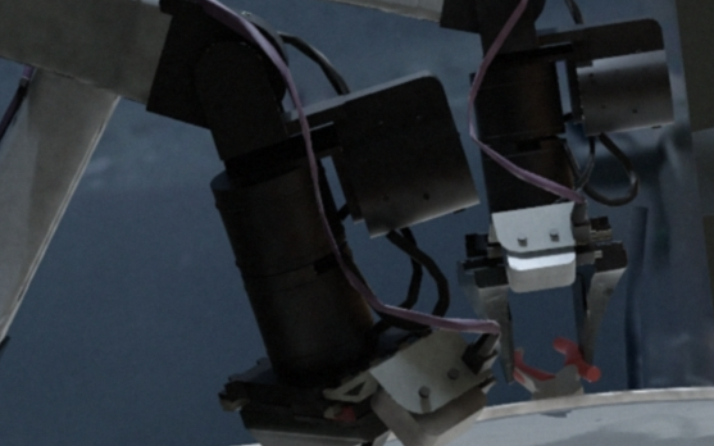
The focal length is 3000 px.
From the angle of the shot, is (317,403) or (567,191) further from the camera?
(567,191)

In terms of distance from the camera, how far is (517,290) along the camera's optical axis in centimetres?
185.7

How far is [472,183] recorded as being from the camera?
4.903 feet

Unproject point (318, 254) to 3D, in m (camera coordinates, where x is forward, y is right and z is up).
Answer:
(1.500, -0.019, -0.016)

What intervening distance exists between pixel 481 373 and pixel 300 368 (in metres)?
0.100

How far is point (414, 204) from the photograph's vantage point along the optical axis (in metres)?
1.496

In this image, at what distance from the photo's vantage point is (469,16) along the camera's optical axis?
191.0 centimetres

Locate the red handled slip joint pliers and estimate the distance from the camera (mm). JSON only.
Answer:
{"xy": [528, 377], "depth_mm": 1942}

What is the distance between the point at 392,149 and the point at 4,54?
197 millimetres

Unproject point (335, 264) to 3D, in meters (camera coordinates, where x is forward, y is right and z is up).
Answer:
(1.511, -0.011, -0.021)

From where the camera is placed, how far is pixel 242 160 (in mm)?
1507

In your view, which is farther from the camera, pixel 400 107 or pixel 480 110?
pixel 480 110

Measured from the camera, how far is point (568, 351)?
1.997 m

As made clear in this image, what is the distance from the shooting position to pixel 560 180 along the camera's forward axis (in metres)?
1.929

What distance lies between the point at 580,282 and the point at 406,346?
470 mm

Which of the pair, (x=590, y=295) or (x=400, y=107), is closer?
(x=400, y=107)

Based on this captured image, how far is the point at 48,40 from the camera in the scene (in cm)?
148.0

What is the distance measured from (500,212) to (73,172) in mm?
277
